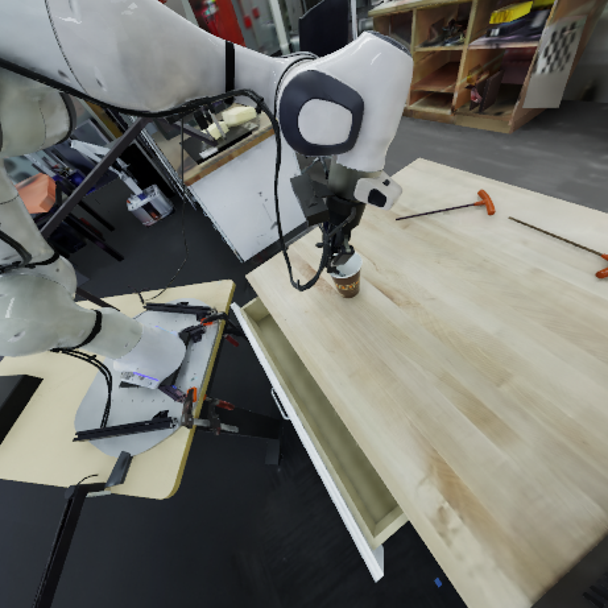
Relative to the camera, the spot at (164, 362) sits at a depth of 25.8 in.
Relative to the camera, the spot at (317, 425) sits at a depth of 24.3 in.
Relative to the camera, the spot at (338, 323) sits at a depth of 23.3 in.
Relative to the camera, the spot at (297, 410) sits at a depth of 22.0 in.
